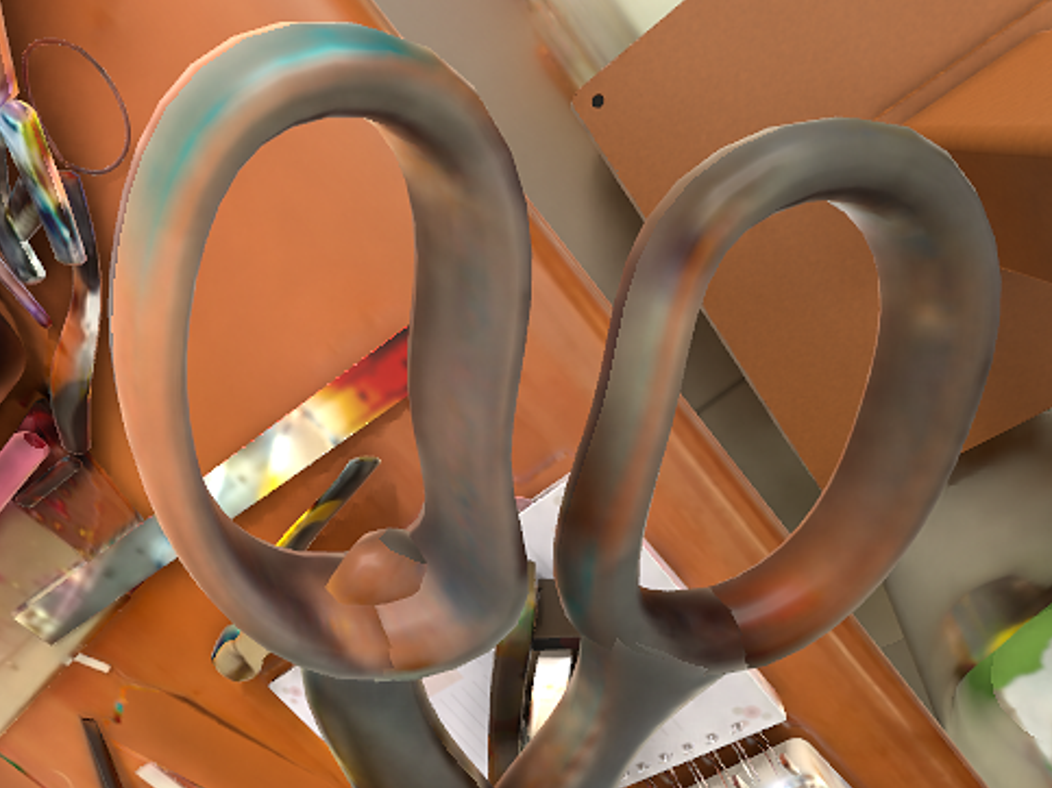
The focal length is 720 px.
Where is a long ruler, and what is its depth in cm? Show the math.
Pixel: (375, 390)
Edge pixels: (304, 402), (336, 446)
Size in pixels = √((336 - 304)² + (446 - 402)²) = 54 px
Actual size ≈ 2.4 cm
Distance = focal length × actual size / size in pixels = 720 × 2.4 / 54 = 32.0 cm
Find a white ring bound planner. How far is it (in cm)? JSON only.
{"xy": [689, 739], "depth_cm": 35.8}
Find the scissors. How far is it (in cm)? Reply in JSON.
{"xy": [349, 614], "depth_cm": 8.9}
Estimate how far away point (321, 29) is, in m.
0.06
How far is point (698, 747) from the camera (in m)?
0.36
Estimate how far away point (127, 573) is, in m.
0.38
